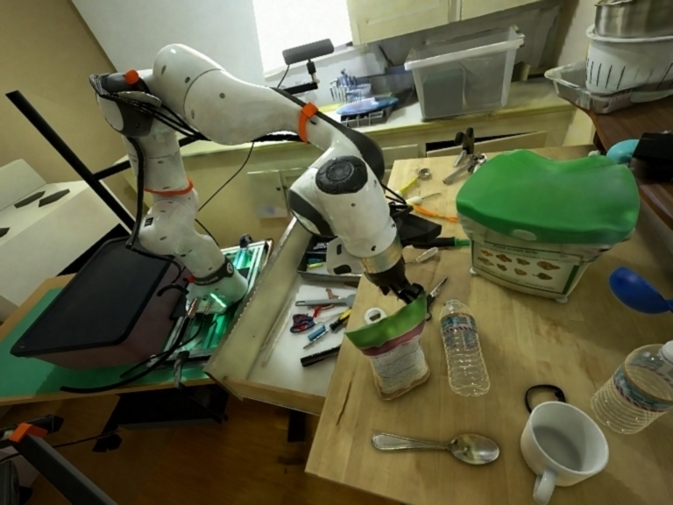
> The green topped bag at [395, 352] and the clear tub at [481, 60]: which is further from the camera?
the clear tub
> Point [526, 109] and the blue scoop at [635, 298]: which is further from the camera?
point [526, 109]
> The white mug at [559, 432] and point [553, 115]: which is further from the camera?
point [553, 115]
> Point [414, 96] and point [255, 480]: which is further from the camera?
point [414, 96]
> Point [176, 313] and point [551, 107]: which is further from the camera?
point [551, 107]
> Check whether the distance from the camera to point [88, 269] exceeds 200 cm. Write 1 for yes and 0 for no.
0
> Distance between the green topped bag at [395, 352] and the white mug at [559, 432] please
26.7 cm
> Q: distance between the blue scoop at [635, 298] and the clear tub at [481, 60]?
114.7 cm
